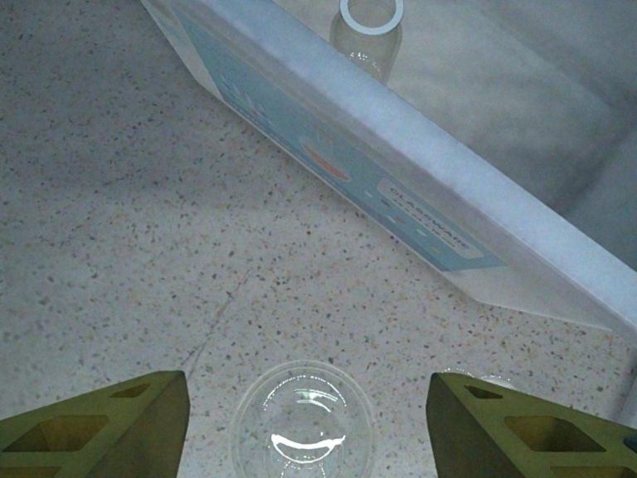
[INFO] depth to the point at [384, 175]: 0.175 metres
[INFO] camera-nearest of the point at [93, 87] and the point at [513, 427]: The point at [513, 427]
[INFO] sensor-to-point at [404, 281] distance: 0.275 metres
[INFO] estimated depth of the point at [444, 316]: 0.272 metres
[INFO] measured distance the point at [444, 316] to the point at [404, 281]: 0.035 metres
